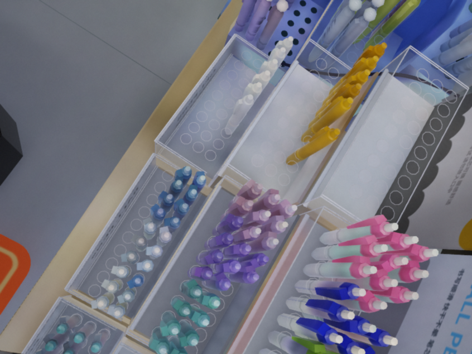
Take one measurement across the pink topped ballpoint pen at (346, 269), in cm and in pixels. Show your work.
Physical span ≈ 1.5 cm
Edges: (346, 256), (346, 278)
Span in the image = 278 - 256 = 22 px
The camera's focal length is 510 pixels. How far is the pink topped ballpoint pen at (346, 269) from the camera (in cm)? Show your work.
Distance from the camera = focal length * physical span / span in the image = 510 * 1.5 / 22 = 34.8 cm
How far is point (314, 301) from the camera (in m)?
0.362
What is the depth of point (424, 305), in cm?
34.7
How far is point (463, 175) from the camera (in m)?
0.402
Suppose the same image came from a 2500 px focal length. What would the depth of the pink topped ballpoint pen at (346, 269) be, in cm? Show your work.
Distance from the camera = focal length * physical span / span in the image = 2500 * 1.5 / 22 = 170.5 cm
